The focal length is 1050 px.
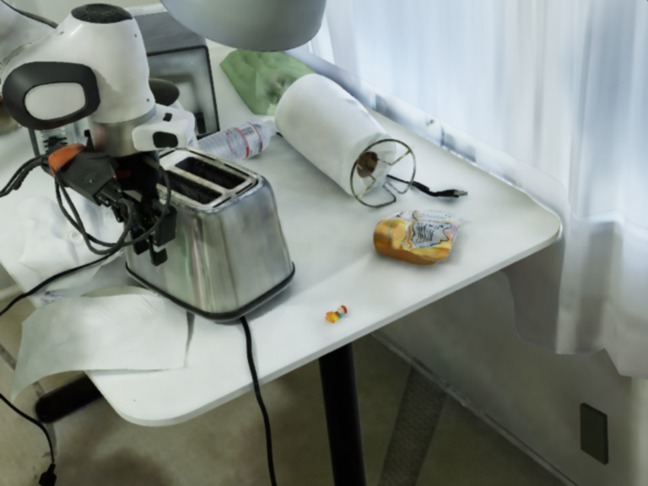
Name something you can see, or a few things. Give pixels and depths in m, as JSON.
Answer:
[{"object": "white paper towel roll", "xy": [305, 126], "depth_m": 1.917}, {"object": "orange snack bag", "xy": [409, 234], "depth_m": 1.670}, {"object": "white paper sheet", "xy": [82, 321], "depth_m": 1.557}, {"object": "black power cord", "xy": [270, 463], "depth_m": 1.467}]

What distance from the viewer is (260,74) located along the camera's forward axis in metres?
2.224

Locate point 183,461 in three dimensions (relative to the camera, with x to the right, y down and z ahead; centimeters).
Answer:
(-31.9, 49.5, 239.1)

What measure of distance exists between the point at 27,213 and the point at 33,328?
28.5cm

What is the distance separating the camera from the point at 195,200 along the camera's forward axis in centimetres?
158.1

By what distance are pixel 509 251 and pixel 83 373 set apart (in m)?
1.410

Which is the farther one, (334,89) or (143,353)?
(334,89)

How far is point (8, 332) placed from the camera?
9.419 feet

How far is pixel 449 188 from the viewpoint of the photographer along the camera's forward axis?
1842mm

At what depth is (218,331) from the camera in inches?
60.99

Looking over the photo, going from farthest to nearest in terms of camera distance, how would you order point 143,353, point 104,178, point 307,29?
point 143,353 > point 104,178 > point 307,29

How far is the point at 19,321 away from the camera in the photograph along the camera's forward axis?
2910 millimetres

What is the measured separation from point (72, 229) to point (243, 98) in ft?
1.860

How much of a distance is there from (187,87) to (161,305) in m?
0.561

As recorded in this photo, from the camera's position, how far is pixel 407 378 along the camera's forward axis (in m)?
2.567

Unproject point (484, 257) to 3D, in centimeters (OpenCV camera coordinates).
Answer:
(25.2, 2.3, 165.2)

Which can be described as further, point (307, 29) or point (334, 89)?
point (334, 89)

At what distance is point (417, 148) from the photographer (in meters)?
1.979
